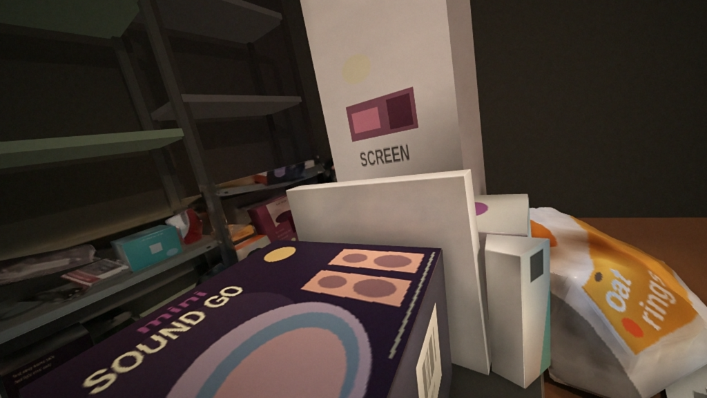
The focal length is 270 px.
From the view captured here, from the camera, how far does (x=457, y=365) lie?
172mm

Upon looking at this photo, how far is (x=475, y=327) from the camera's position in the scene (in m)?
0.157

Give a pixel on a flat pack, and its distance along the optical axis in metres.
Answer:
(97,273), 0.934 metres

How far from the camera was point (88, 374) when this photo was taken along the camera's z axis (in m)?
0.111

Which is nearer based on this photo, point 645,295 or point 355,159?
point 645,295

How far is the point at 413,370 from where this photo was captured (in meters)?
0.097

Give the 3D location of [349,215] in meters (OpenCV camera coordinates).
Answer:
(-0.003, 0.012, 0.192)

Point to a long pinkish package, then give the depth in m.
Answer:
(67, 259), 0.874 m

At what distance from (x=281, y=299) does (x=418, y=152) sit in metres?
0.274

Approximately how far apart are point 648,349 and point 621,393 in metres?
0.046

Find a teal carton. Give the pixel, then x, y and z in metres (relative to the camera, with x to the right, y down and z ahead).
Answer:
(163,248), at (-0.769, 0.200, 1.074)

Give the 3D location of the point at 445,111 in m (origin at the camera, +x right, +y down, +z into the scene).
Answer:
(0.112, -0.106, 0.322)

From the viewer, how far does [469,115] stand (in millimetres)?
378

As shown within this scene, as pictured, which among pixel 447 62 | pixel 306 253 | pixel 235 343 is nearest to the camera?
pixel 235 343

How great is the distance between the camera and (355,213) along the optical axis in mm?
187

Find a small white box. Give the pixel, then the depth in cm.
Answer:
(518,294), 13.8 cm

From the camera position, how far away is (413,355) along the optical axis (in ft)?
0.319

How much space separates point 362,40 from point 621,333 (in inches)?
16.45

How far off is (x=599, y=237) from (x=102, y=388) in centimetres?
49.3

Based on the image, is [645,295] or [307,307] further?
[645,295]

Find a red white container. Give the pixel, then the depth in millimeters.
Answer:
(187, 221), 1215 millimeters

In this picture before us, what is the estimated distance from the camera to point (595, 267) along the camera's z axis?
0.876ft
